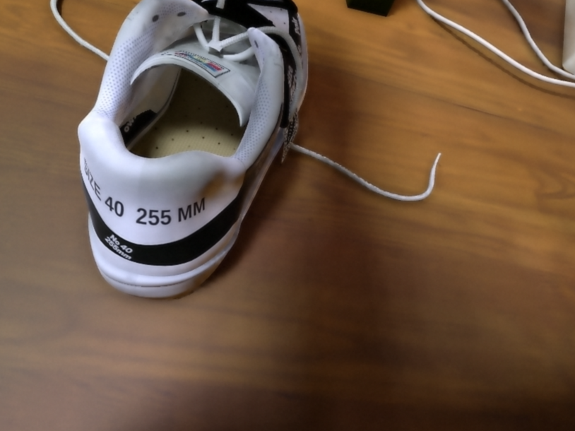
<question>How far does the spot at column 25, row 337 lie from the point of view of this shot (cm)? Digits only.</question>
<answer>22</answer>
<question>Depth of the spot at column 344, row 299 from the viewer (cm)? Digits only.</question>
<answer>28</answer>
<question>What is the distance between the camera and the spot at column 240, row 99 (cm)? Digits only.</question>
<answer>23</answer>
<question>How much more depth does the spot at column 344, row 252 have than the spot at column 268, row 27 (cm)? Digits only.</question>
<answer>5</answer>
<question>Estimate the real-world distance between the spot at column 240, row 99 and the spot at column 416, row 399. In cm, please. Digits only.</question>
<answer>21</answer>
